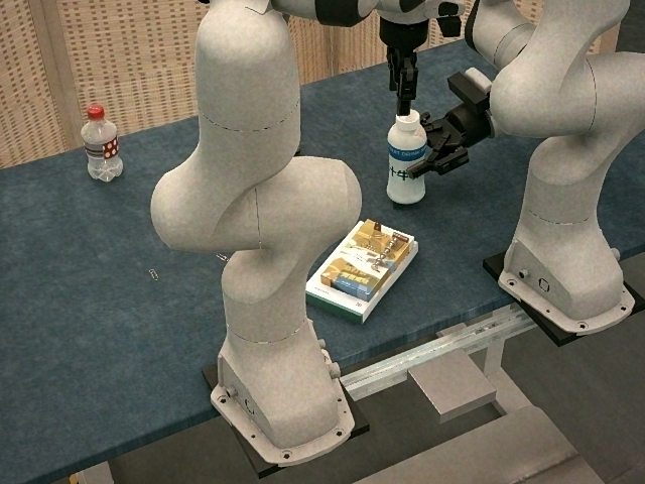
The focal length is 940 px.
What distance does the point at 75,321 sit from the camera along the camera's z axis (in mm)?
1490

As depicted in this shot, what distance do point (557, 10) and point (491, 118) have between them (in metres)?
0.383

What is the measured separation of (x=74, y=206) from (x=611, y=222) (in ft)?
3.140

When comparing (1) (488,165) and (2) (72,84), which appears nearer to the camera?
(1) (488,165)

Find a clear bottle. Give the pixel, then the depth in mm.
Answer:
(101, 164), 1719 mm

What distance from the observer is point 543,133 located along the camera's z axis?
1300 millimetres

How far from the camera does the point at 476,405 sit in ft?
4.654

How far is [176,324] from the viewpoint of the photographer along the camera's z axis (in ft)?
4.859

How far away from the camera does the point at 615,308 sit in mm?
1461

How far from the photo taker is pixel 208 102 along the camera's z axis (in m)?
0.953

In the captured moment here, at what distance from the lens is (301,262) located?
3.800ft

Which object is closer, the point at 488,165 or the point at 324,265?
the point at 324,265

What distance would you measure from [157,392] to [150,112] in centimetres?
123.6

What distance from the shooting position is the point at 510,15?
1.592 metres

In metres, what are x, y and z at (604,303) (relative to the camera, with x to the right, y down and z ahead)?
(0.431, 0.093, 1.437)

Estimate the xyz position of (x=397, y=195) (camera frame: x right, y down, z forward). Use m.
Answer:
(0.132, -0.082, 1.654)

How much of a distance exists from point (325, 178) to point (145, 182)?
718 millimetres

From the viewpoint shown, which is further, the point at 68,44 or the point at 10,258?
the point at 68,44

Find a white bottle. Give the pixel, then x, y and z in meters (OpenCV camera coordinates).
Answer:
(398, 139), at (0.128, -0.172, 1.577)

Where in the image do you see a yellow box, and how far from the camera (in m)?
(342, 270), 1.504 m
